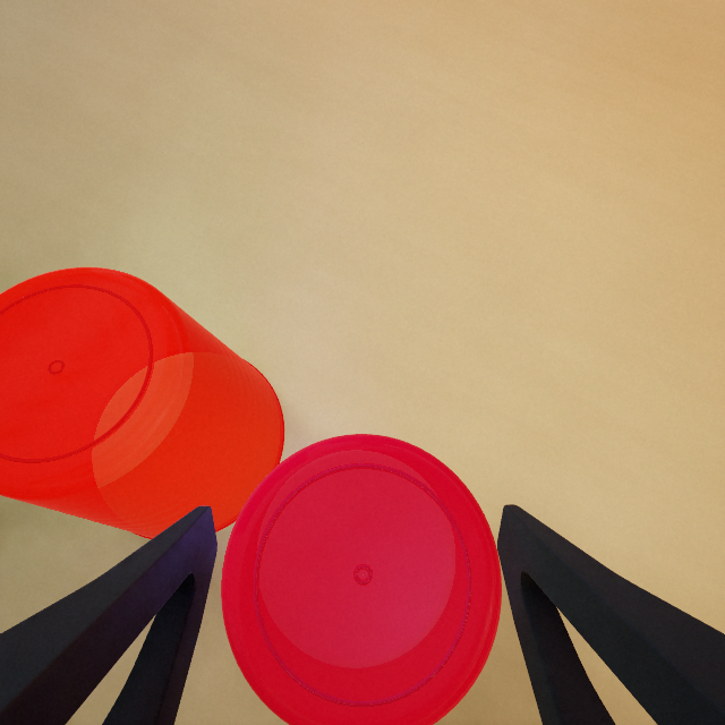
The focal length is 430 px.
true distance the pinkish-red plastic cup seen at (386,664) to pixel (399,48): 300 mm.
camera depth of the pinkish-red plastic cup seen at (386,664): 77 mm.
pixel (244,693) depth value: 144 mm.
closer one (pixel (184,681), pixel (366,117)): Pixel (184,681).
